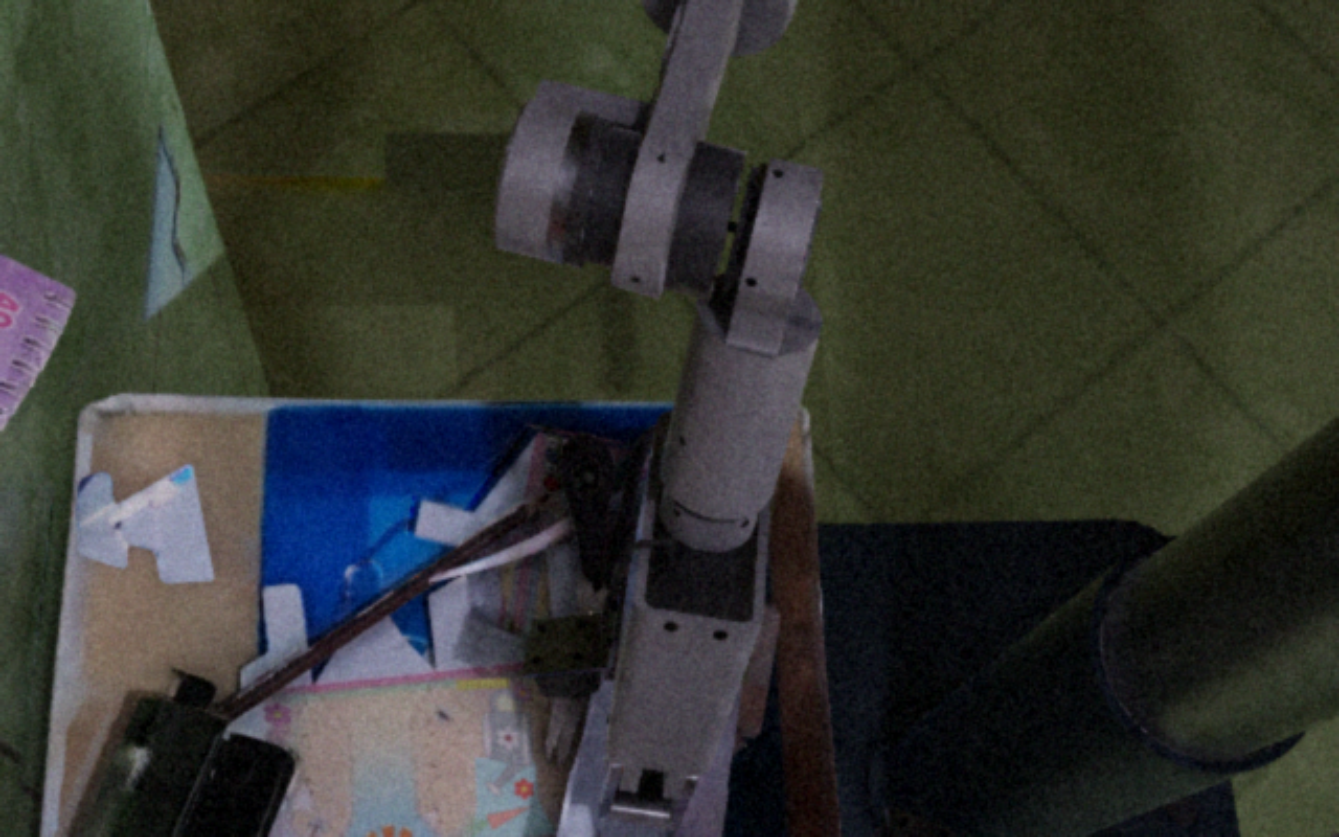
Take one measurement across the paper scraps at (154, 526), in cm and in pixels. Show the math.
Actual size ≈ 5.6 cm
Edges: (77, 534), (202, 522)
Size in pixels = sqrt((202 - 77)^2 + (534 - 522)^2) = 126 px
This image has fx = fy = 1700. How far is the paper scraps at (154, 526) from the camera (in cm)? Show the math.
Depth = focal length * actual size / size in pixels = 1700 * 5.6 / 126 = 75.6 cm
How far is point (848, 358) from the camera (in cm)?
201.9
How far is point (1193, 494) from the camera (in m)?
2.006
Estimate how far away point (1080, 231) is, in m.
2.120
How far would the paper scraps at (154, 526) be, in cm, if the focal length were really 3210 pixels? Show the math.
Depth = focal length * actual size / size in pixels = 3210 * 5.6 / 126 = 142.7 cm
